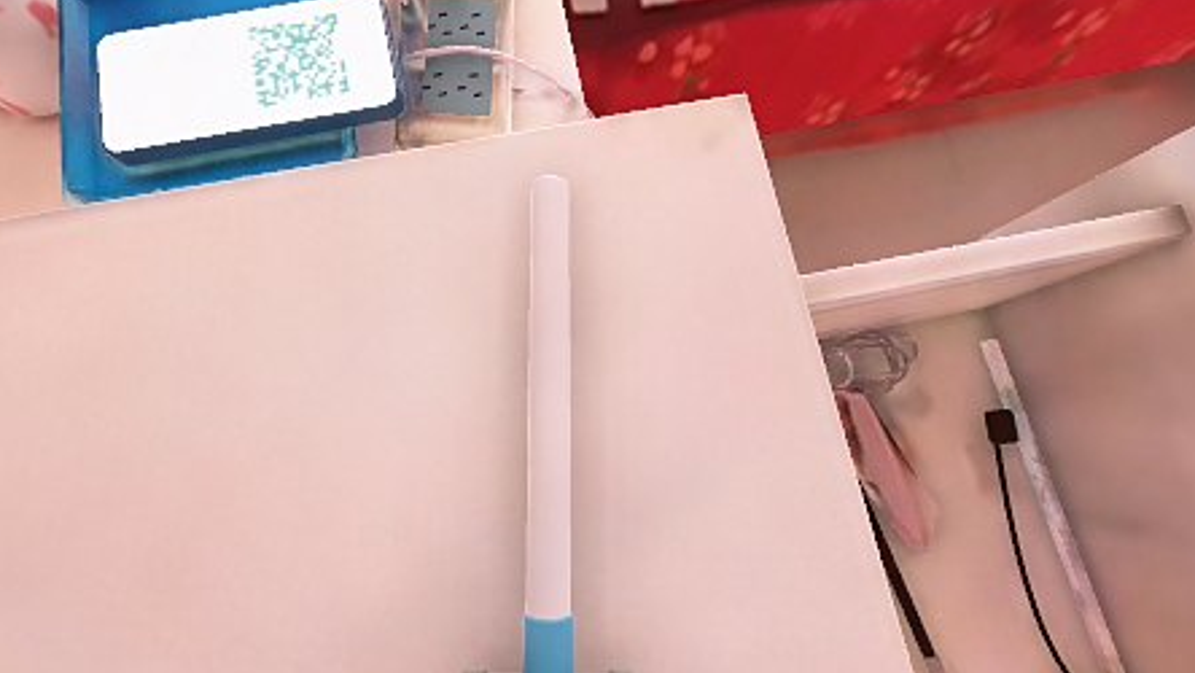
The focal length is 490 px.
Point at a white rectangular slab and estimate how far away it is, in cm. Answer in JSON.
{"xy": [187, 87], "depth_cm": 24.7}
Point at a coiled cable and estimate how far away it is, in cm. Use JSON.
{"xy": [889, 345], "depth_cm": 25.7}
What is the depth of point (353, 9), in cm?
25.5
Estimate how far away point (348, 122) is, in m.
0.25
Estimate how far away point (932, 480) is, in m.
0.25
